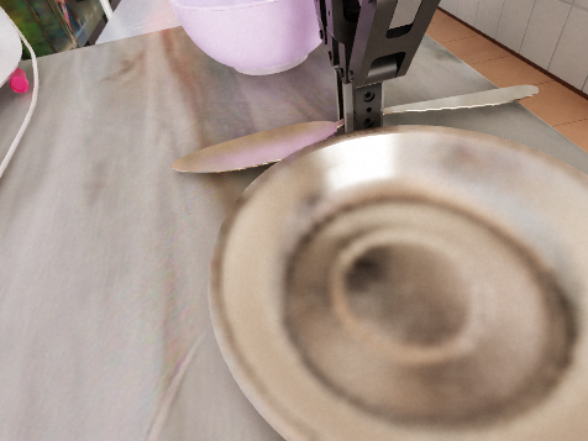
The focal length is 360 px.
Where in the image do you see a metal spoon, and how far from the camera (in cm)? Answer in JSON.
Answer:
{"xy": [246, 157], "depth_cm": 23.1}

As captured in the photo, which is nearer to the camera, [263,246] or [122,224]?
[263,246]

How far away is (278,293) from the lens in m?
0.157

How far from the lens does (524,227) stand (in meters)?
0.162

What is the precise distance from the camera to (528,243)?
0.159 m

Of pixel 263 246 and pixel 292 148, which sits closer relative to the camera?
pixel 263 246

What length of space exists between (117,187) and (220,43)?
0.438ft

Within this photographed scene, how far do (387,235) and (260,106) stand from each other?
159mm

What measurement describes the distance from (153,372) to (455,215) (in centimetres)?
15.1

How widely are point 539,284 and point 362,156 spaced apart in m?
0.092

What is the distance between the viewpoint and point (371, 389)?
128mm

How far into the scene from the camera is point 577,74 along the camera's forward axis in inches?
60.65

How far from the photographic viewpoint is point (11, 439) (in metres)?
0.128

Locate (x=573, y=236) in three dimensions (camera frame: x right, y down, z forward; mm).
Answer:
(107, 6, 146)

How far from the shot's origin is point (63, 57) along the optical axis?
16.65 inches

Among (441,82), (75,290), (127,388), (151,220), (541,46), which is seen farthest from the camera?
(541,46)

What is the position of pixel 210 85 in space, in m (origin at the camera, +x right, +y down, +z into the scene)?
(-0.075, -0.119, 0.315)

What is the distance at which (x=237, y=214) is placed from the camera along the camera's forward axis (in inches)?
6.02
